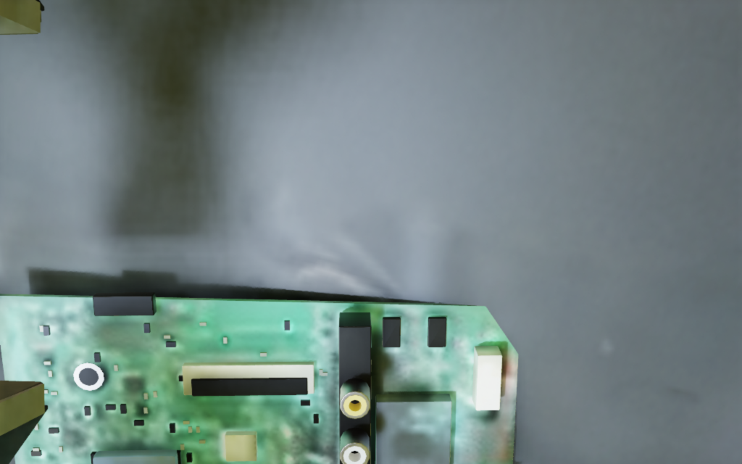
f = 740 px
Please say distance from gripper finger tip until pixel (509,72). Roughly is fine. Reply in plain English.

It's 12 centimetres.

How far does the hand have to reach forward to get level with pixel (85,391)? Roughly is fine. Reply in plain English.

5 centimetres.

How big is the sideways gap from the hand to pixel (256,89), and which way? Roughly is fine. Reply in plain English.

About 4 centimetres right, I think.

